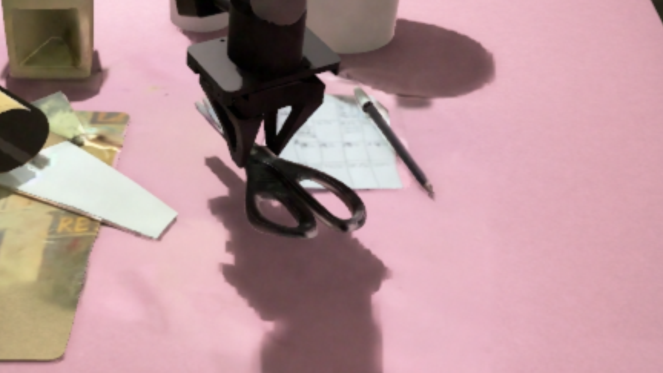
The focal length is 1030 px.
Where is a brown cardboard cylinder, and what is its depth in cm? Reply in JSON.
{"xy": [16, 125], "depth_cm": 90.3}
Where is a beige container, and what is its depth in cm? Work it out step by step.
Pixel: (48, 45)
Endpoints: (3, 16), (93, 16)
Size in the image = 93 - 3 = 90 px
Physical size ≈ 8.2 cm
Depth = focal length · physical size / size in the image = 1030 · 8.2 / 90 = 93.8 cm
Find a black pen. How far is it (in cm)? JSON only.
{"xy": [373, 111], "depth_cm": 96.7}
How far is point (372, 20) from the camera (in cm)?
106.7
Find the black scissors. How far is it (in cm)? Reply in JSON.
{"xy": [281, 172], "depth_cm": 81.5}
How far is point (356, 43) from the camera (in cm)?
107.8
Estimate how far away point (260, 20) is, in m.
0.723
